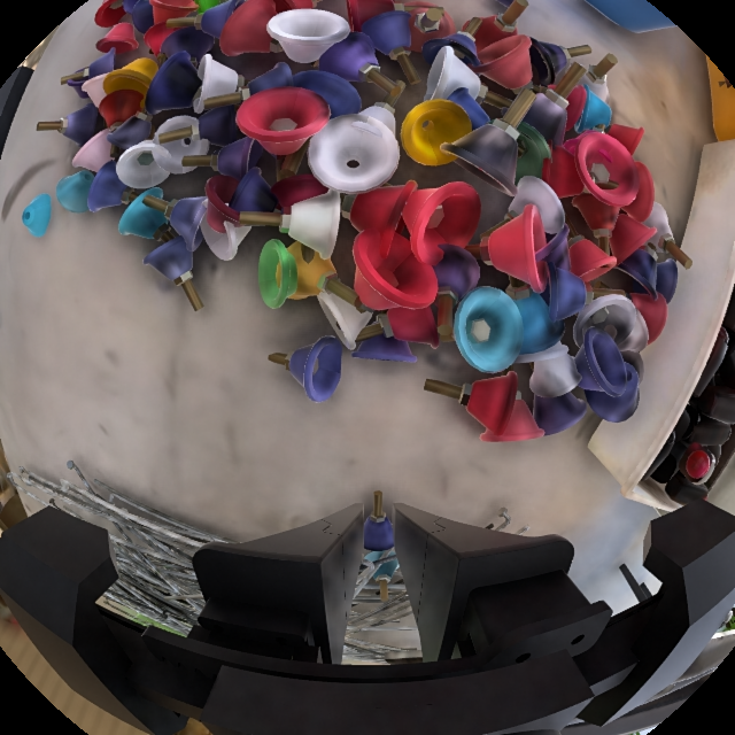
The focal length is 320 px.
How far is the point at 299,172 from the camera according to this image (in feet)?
0.305

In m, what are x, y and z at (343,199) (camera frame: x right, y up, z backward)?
(-0.007, 0.050, -0.085)

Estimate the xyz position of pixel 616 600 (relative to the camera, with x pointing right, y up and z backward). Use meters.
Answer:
(0.278, -0.260, -0.208)

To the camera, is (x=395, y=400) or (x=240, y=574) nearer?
(x=240, y=574)

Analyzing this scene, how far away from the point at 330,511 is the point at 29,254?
21.8 cm

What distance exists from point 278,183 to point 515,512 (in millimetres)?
180

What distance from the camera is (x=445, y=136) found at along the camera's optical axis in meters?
0.078

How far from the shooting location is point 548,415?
0.108 m

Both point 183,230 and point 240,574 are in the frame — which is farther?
point 183,230

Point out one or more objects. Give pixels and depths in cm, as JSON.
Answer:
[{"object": "blue cap", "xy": [594, 106], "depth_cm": 6.5}, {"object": "red flared cup", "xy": [273, 115], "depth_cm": 7.0}]

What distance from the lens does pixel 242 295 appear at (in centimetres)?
10.7

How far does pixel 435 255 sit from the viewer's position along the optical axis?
0.290ft

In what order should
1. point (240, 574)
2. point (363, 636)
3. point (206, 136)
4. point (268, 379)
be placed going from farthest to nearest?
1. point (363, 636)
2. point (268, 379)
3. point (206, 136)
4. point (240, 574)

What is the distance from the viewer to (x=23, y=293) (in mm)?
101

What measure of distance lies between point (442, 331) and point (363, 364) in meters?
0.041

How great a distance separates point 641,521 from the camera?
160 mm

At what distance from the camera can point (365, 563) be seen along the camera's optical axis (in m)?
0.119

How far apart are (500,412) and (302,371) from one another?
0.068m
